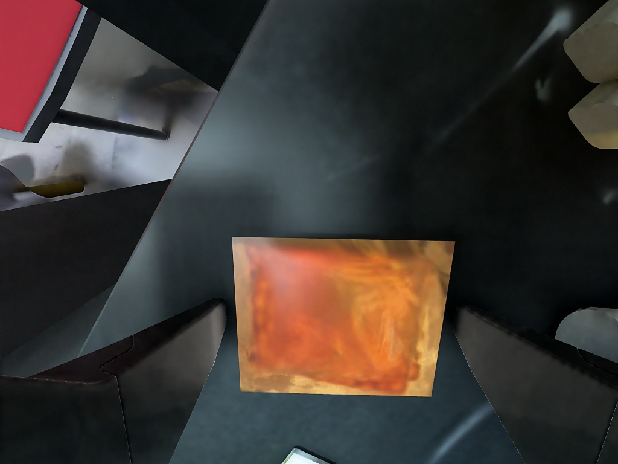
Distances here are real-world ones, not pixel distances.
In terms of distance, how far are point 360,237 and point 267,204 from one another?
3.4cm

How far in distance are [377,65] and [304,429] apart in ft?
0.453

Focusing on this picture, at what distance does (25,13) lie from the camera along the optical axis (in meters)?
0.353

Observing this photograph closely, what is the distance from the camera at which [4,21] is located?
0.356 m

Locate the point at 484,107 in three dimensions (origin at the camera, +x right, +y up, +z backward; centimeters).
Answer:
(5.4, 3.8, -9.1)

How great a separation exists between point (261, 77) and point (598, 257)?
12.8 centimetres

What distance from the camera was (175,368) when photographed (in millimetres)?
73

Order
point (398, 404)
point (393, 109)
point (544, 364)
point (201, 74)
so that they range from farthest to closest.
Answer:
1. point (201, 74)
2. point (398, 404)
3. point (393, 109)
4. point (544, 364)

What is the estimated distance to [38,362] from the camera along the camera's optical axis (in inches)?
10.99

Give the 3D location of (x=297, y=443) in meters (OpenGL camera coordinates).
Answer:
(-0.005, -0.089, -0.126)

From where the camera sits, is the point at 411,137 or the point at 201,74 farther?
the point at 201,74

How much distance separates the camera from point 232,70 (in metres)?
0.089

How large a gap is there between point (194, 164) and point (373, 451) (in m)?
0.136

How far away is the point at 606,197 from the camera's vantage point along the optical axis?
97mm

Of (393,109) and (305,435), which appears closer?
(393,109)

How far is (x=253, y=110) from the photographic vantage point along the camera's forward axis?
0.092m

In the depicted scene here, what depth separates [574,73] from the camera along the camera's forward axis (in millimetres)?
88
